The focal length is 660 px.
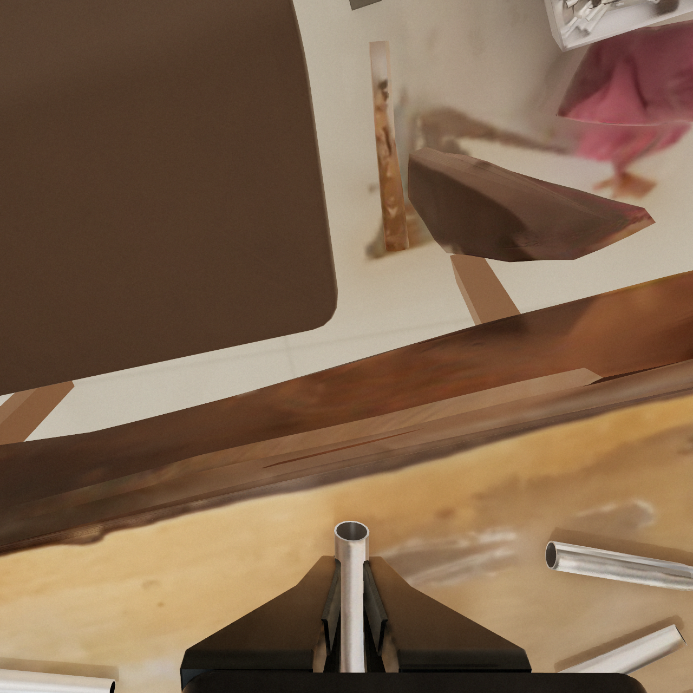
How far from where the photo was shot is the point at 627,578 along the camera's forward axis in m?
0.19

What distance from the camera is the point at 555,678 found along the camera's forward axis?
0.321 ft

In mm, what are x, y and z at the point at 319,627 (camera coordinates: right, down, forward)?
(-5, 49, 115)

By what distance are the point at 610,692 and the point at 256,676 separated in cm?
5.2

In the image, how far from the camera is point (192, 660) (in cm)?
10.1

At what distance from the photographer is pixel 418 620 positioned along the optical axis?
4.67 inches

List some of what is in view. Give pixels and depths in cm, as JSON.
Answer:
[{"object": "loose silver tube", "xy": [645, 646], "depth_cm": 19.9}]

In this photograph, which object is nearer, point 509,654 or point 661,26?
point 509,654

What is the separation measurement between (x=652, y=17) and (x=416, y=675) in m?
0.74

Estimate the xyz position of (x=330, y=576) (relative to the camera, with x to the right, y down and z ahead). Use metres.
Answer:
(-0.004, 0.053, 0.152)

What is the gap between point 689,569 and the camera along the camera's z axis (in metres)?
0.19

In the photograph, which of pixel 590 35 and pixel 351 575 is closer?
pixel 351 575

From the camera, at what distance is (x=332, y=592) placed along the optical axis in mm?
137

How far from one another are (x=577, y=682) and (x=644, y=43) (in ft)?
2.81

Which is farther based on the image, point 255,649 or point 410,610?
point 410,610

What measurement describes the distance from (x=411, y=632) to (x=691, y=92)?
2.355 ft

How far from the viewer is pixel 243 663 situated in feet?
0.33

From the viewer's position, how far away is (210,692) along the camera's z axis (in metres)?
0.10
